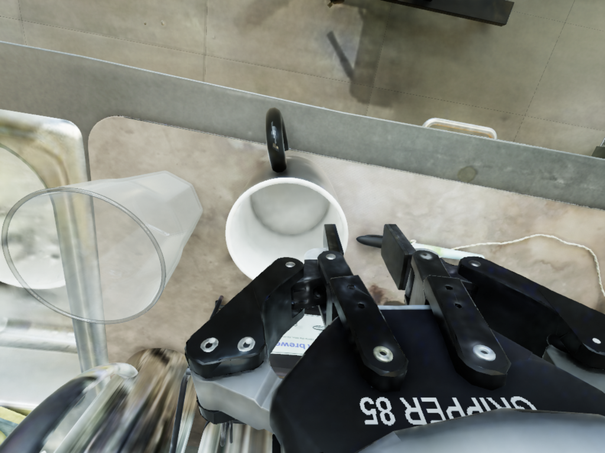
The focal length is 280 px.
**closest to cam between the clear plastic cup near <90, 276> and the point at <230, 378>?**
the point at <230, 378>

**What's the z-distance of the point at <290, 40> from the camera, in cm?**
95.5 cm

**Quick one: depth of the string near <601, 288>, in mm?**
321 mm

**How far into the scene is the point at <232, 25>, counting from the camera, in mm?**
935 mm

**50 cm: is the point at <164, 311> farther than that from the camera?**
no

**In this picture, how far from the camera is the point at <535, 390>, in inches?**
2.7 in

